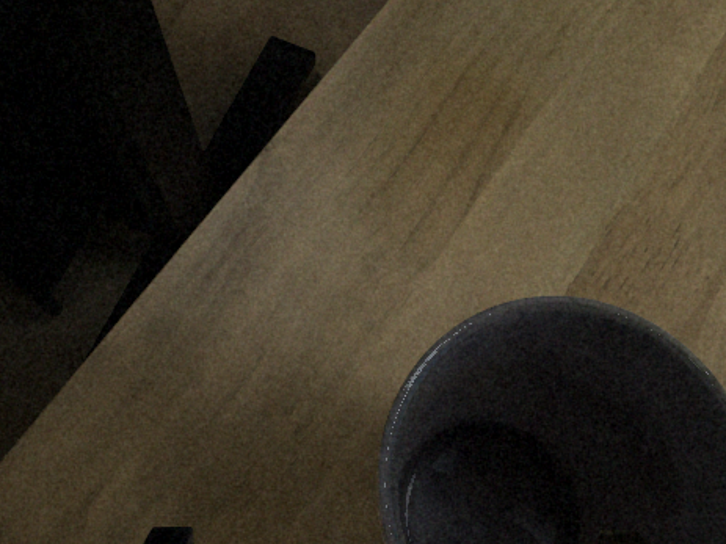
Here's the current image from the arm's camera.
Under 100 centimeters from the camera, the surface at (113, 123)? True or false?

True.

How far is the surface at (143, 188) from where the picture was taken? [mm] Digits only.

814

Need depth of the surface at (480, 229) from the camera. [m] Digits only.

0.336

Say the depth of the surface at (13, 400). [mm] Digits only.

984

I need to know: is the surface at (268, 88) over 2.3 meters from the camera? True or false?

False.

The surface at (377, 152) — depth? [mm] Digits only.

347

